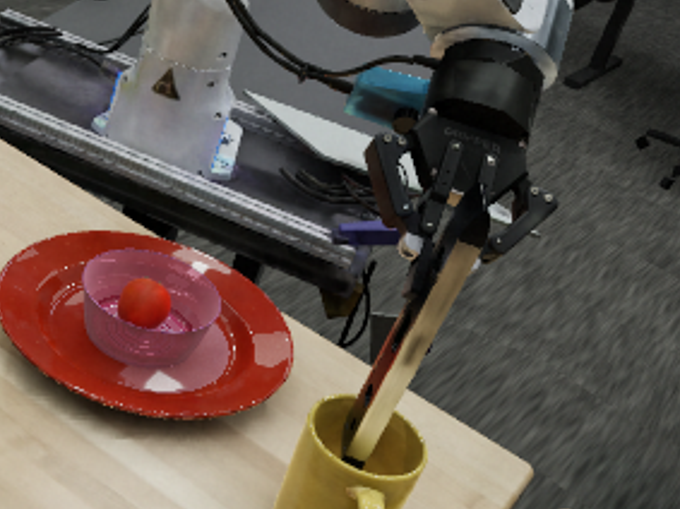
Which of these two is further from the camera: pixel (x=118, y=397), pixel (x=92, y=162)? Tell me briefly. Pixel (x=92, y=162) is more distant.
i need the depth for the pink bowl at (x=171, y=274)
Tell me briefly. Its depth is about 38.6 inches.
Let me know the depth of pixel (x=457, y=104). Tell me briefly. Its depth is about 29.4 inches.
